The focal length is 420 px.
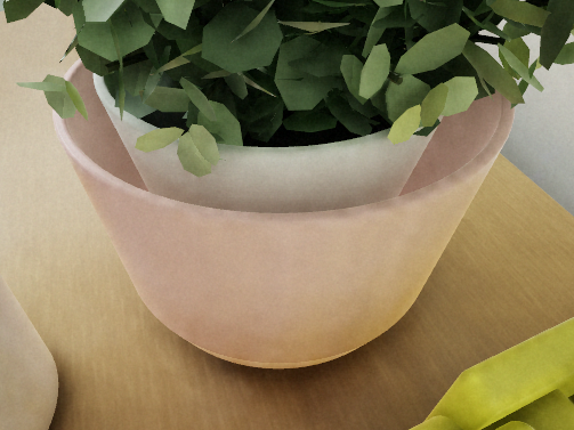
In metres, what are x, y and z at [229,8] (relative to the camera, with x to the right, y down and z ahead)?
(-0.011, -0.037, 0.080)

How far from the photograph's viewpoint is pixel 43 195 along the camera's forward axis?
207mm

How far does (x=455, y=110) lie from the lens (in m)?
0.08

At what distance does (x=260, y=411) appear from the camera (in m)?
0.13

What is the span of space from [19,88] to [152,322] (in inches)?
9.03

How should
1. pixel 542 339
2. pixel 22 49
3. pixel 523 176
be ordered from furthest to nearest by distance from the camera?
pixel 22 49 > pixel 523 176 > pixel 542 339

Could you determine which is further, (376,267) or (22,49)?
(22,49)

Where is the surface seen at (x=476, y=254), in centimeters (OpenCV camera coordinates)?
(8.0, 1.9, 18.6)

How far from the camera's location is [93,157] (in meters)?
0.12

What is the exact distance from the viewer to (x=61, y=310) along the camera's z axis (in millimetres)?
157

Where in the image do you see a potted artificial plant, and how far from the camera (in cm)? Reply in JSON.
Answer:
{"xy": [283, 41], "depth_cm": 9.7}

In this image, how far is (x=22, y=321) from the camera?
112 millimetres

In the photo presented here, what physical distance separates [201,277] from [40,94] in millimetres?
259

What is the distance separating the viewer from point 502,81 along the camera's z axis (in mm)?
84

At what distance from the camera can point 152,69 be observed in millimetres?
88

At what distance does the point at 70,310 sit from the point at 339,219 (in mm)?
129

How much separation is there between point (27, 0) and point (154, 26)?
0.86 inches

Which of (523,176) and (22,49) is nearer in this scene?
(523,176)
